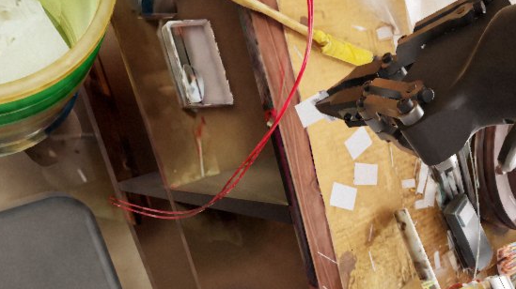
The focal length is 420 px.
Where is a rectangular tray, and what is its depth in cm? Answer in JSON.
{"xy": [200, 38], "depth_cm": 67.0}
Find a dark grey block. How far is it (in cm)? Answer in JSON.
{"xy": [454, 207], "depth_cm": 45.9}
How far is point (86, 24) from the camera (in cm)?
50.8
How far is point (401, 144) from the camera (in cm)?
22.2
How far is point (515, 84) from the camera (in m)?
0.16
